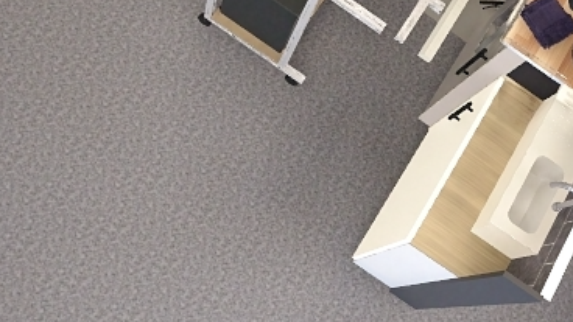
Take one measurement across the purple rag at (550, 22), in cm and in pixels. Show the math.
Actual span ≈ 10.9 cm
Endpoints: (535, 0), (562, 40)
Span in pixels = sqrt((562 - 535)^2 + (40 - 0)^2) = 48 px
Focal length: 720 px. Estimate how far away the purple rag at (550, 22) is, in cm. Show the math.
Depth = focal length * actual span / span in pixels = 720 * 10.9 / 48 = 163.5 cm
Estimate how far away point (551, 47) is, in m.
1.611
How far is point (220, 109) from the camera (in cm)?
201.7
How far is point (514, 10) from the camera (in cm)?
175.2
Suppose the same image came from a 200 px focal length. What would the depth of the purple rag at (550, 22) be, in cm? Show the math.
Depth = focal length * actual span / span in pixels = 200 * 10.9 / 48 = 45.4 cm
